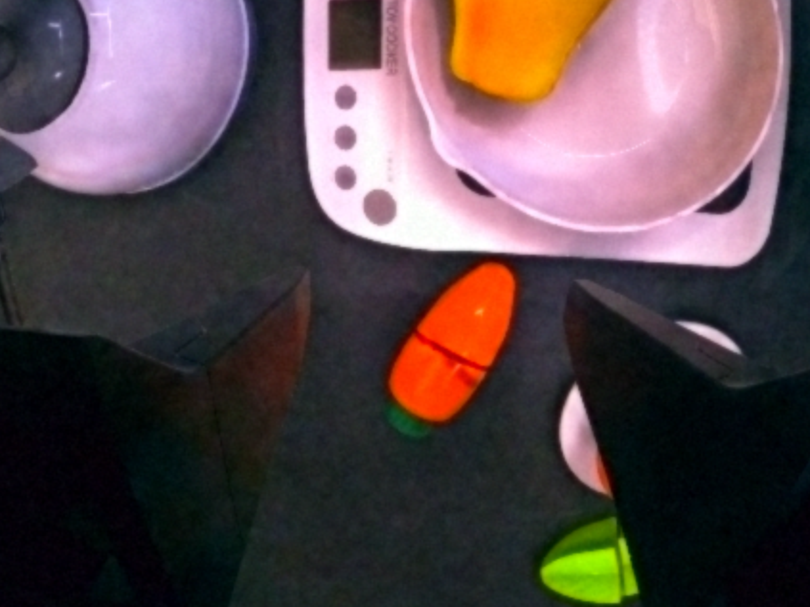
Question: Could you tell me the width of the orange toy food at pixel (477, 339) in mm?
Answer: 28

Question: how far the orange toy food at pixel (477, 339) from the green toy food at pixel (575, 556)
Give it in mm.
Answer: 142

